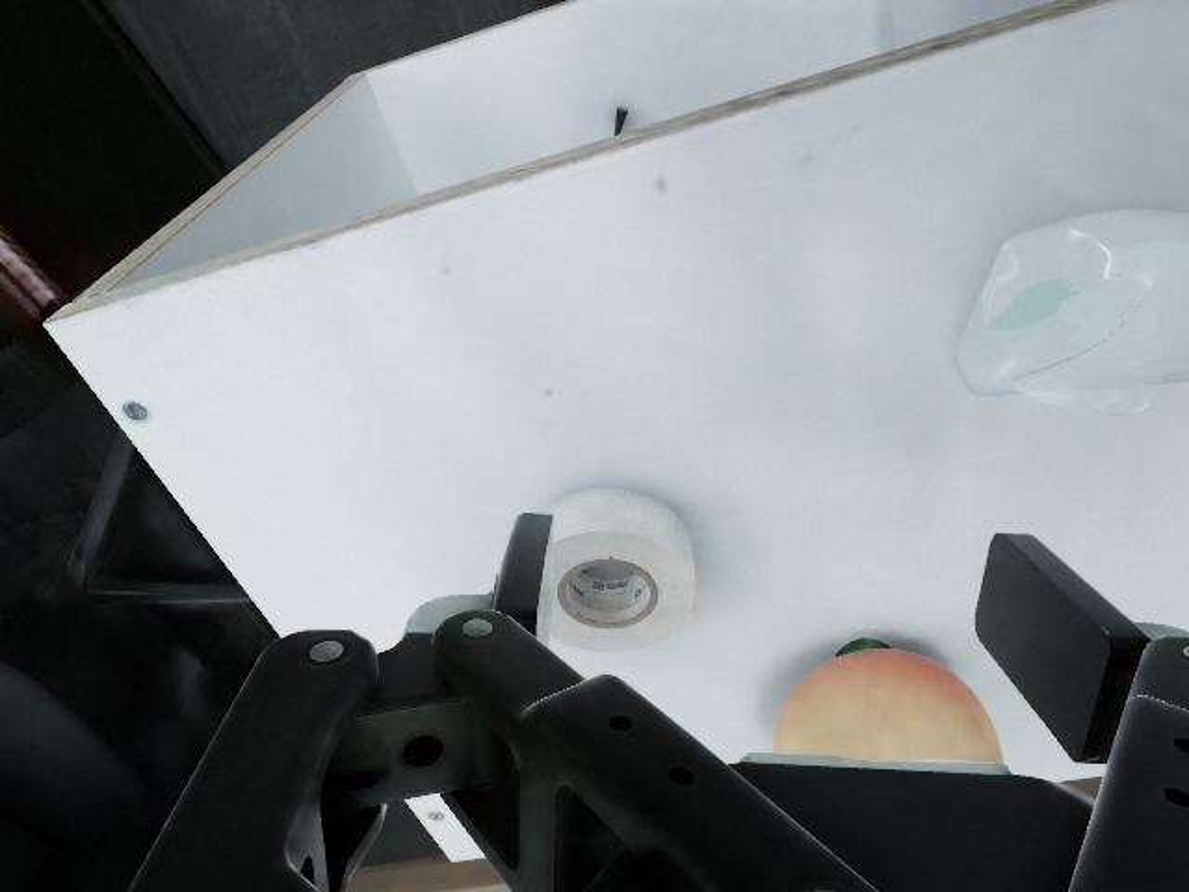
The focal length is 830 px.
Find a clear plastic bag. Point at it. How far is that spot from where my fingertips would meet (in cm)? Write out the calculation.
Where the fingertips would meet: at (757, 542), depth: about 16.6 cm
Clear plastic bag: at (1071, 346), depth: about 20.3 cm
Ahead = object depth - fingertip depth = 20.3 - 16.6 = 3.7 cm
Right of the fingertips: about 8.4 cm
Down from the fingertips: about -4.4 cm
Total distance = sqrt(ahead^2 + right^2 + down^2) = sqrt(3.7^2 + 8.4^2 + (-4.4)^2) = 10.2 cm
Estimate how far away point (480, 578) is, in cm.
28.3
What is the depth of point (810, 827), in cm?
8.2
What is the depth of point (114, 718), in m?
1.298
